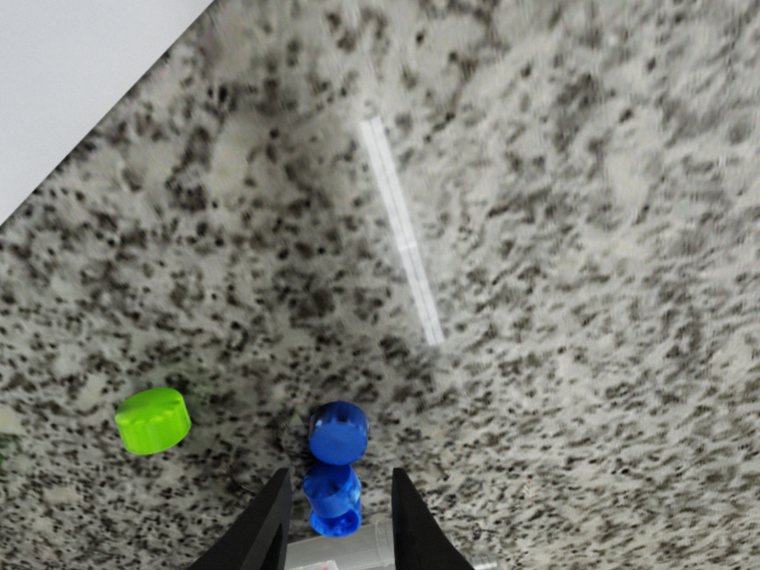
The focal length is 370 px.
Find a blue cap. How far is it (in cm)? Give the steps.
Location: (345, 420)
Edges: (338, 401), (338, 465)
Size in pixels = 465 − 401 = 64 px
Actual size ≈ 2.4 cm
Distance = focal length × actual size / size in pixels = 370 × 2.4 / 64 = 13.9 cm
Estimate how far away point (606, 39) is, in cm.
8.7
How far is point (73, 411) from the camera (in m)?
0.14
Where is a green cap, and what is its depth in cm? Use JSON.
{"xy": [147, 412], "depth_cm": 11.9}
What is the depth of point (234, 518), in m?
0.16
